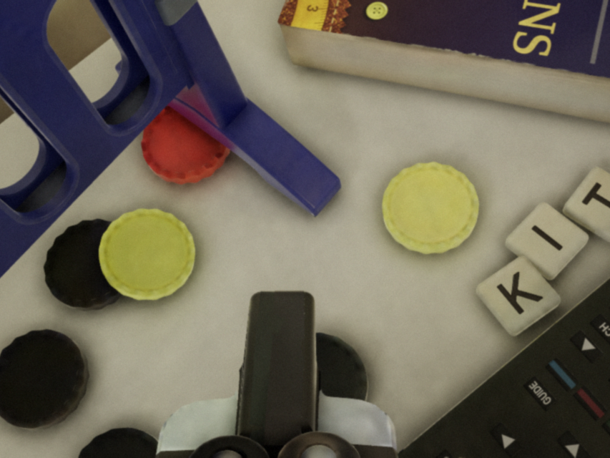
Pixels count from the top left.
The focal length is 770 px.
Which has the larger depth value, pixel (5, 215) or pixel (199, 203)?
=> Between pixel (5, 215) and pixel (199, 203), the object deeper in the scene is pixel (199, 203).
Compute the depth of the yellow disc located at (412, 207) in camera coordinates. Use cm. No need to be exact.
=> From where the picture was taken, the yellow disc located at (412, 207) is about 26 centimeters away.
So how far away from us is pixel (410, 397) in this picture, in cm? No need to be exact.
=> Relative to the camera, pixel (410, 397) sits at a depth of 24 centimeters.
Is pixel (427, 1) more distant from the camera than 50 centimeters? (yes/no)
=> no
